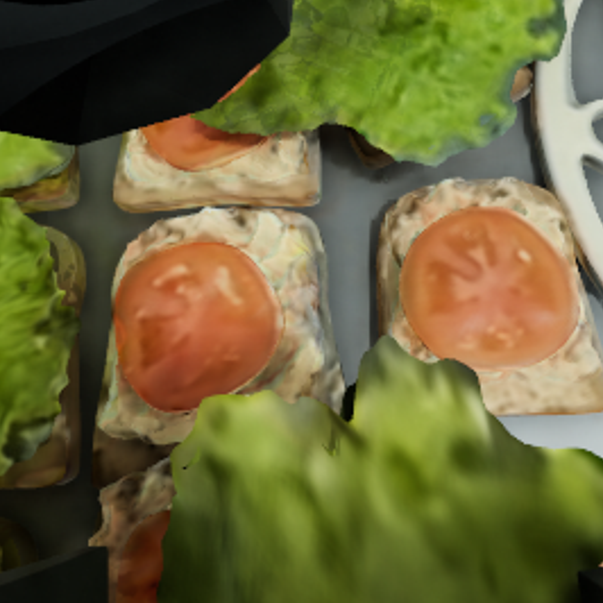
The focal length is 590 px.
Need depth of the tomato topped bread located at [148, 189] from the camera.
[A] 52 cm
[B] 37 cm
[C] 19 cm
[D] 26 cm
[D]
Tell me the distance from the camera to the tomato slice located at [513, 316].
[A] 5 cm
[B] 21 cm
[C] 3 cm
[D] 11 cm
[B]
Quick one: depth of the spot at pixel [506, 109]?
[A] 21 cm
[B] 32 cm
[A]
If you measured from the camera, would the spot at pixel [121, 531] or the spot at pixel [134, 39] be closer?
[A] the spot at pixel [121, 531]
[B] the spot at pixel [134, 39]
[B]
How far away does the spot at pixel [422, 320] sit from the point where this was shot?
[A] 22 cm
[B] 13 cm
[A]
